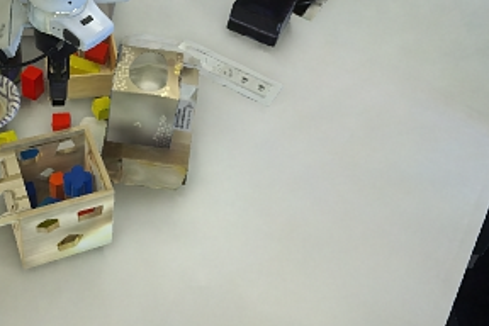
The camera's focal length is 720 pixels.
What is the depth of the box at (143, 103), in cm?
123.8
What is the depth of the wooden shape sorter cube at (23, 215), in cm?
111.1
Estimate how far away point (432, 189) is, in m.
1.370
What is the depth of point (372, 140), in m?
1.431
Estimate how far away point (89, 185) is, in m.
1.127
